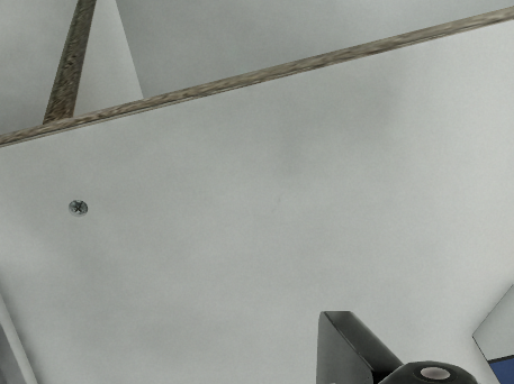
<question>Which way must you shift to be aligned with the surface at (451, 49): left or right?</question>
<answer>right</answer>
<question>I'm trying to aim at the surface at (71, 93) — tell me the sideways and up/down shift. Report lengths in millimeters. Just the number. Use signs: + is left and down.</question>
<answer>+26, -53</answer>
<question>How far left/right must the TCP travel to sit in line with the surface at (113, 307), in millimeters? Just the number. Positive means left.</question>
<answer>+9</answer>
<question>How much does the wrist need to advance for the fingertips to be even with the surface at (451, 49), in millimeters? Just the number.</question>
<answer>118</answer>
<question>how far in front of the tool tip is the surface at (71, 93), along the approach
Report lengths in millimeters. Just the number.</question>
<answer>163</answer>
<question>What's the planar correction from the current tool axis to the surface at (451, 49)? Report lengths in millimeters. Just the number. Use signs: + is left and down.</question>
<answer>-116, -68</answer>
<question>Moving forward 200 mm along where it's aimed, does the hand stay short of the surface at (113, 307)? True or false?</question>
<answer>false</answer>
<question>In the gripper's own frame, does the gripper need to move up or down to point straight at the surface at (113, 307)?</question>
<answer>down</answer>
